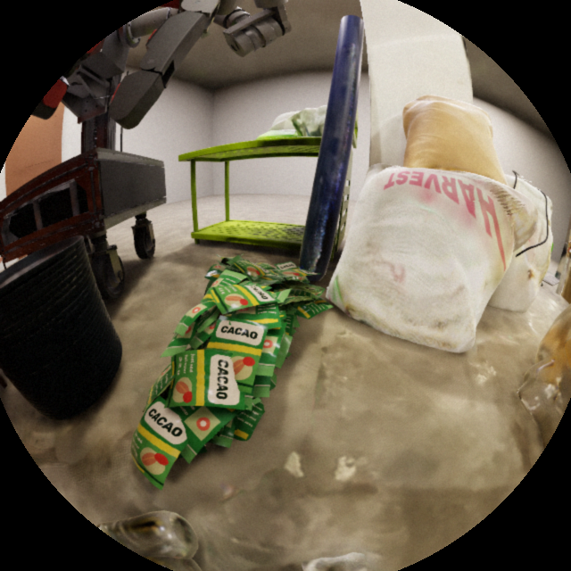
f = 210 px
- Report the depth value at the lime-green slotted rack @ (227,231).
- 925 mm
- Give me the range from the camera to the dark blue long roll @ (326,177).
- 491 mm
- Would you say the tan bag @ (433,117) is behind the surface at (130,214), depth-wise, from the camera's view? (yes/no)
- no
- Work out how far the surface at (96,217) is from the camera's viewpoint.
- 307 mm
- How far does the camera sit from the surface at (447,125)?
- 237 mm
